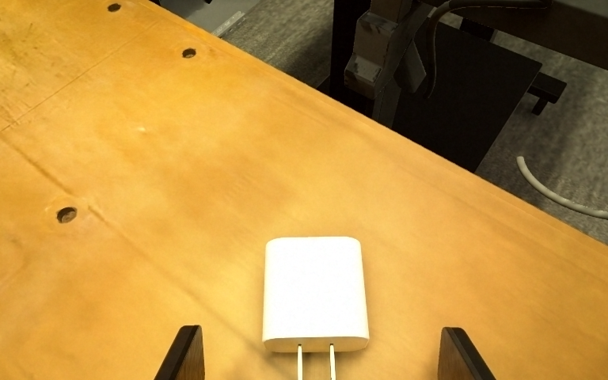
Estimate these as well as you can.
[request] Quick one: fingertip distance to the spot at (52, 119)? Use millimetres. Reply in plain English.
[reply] The gap from the gripper tips to the spot at (52, 119) is around 215 millimetres.
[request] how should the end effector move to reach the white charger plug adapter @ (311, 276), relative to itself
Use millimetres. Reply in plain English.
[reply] To land the fingertips on the white charger plug adapter @ (311, 276), translate the gripper 2 millimetres left, 7 millimetres up and 32 millimetres forward.
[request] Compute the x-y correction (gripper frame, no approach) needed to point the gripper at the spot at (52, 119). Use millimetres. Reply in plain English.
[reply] The sideways and vertical offset from the gripper's axis to the spot at (52, 119) is 158 millimetres left and 62 millimetres up.
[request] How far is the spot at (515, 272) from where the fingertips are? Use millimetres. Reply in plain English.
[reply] The distance separating the spot at (515, 272) from the fingertips is 113 millimetres.
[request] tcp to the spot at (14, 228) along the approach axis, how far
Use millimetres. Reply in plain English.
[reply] Only counting the approach direction, the spot at (14, 228) is forward of the fingertip plane by 79 millimetres.
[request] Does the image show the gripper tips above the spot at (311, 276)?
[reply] No.
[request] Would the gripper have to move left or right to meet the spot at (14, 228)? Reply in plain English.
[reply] To grasp the spot at (14, 228), the jaws have to slide left.
